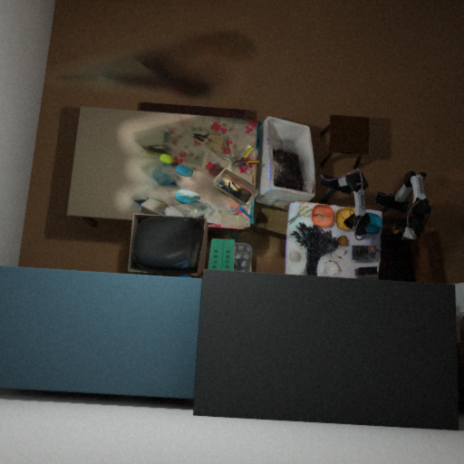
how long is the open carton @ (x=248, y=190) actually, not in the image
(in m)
Estimated 0.28 metres.
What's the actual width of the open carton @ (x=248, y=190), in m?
0.15 metres wide.
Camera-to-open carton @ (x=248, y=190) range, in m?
I'd say 3.50 metres.
